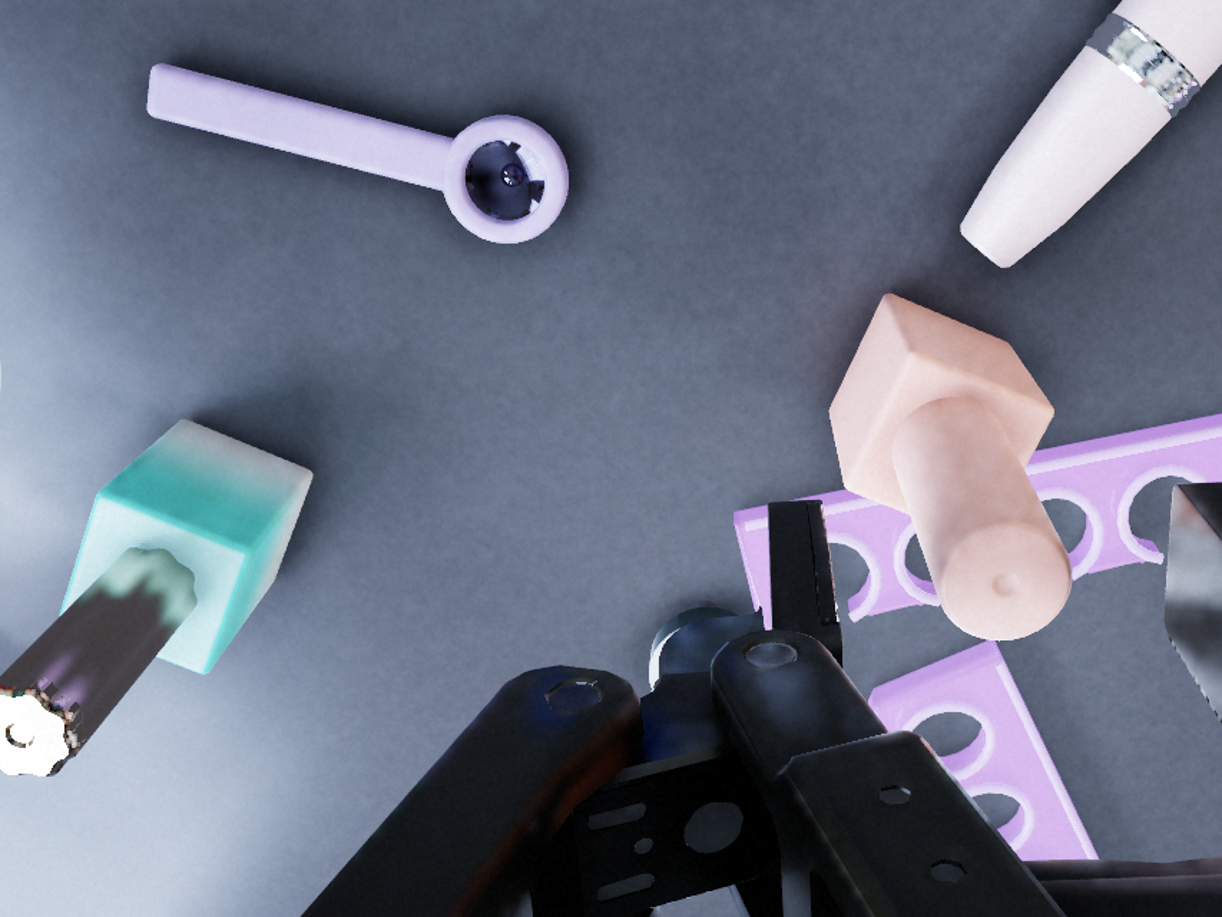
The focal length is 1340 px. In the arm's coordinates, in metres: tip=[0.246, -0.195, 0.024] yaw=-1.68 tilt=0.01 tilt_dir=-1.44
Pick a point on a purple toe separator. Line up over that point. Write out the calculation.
Purple toe separator: at (1118, 457)
Going straight down, the gripper lands at: (947, 447)
Error right in the image: about 0.036 m
Error up in the image: about -0.015 m
Image right, in the arm's axes = (cos(yaw), sin(yaw)) = (cos(-1.68), sin(-1.68)) = (-0.109, -0.994)
Image up, in the arm's axes = (-sin(yaw), cos(yaw)) = (0.994, -0.109)
Move = error right * image right + error up * image up = 0.036 * (-0.109, -0.994) + (-0.015) * (0.994, -0.109) = (-0.019, -0.034) m
Goal = tip + move = (0.246, -0.195) + (-0.019, -0.034) = (0.227, -0.229) m
Length of the move = sqrt((-0.019)^2 + (-0.034)^2) = 0.039 m
Lined up before moving (within 0.02 m)? 0.039 >= 0.02, so no
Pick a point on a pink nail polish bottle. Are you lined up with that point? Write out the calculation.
Pink nail polish bottle: at (897, 356)
Going straight down, the gripper lands at: (947, 447)
Error right in the image: about -0.006 m
Error up in the image: about 0.013 m
Image right, in the arm's axes = (cos(yaw), sin(yaw)) = (cos(-1.68), sin(-1.68)) = (-0.109, -0.994)
Image up, in the arm's axes = (-sin(yaw), cos(yaw)) = (0.994, -0.109)
Move = error right * image right + error up * image up = -0.006 * (-0.109, -0.994) + 0.013 * (0.994, -0.109) = (0.014, 0.005) m
Goal = tip + move = (0.246, -0.195) + (0.014, 0.005) = (0.260, -0.190) m
Length of the move = sqrt(0.014^2 + 0.005^2) = 0.015 m
Lined up (within 0.02 m)? 0.015 < 0.02, so yes
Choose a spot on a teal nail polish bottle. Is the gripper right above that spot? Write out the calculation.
Teal nail polish bottle: at (215, 533)
Going straight down, the gripper lands at: (947, 447)
Error right in the image: about -0.120 m
Error up in the image: about -0.009 m
Image right, in the arm's axes = (cos(yaw), sin(yaw)) = (cos(-1.68), sin(-1.68)) = (-0.109, -0.994)
Image up, in the arm's axes = (-sin(yaw), cos(yaw)) = (0.994, -0.109)
Move = error right * image right + error up * image up = -0.120 * (-0.109, -0.994) + (-0.009) * (0.994, -0.109) = (0.004, 0.120) m
Goal = tip + move = (0.246, -0.195) + (0.004, 0.120) = (0.250, -0.075) m
Length of the move = sqrt(0.004^2 + 0.120^2) = 0.120 m
Lined up (within 0.02 m)? 0.120 >= 0.02, so no
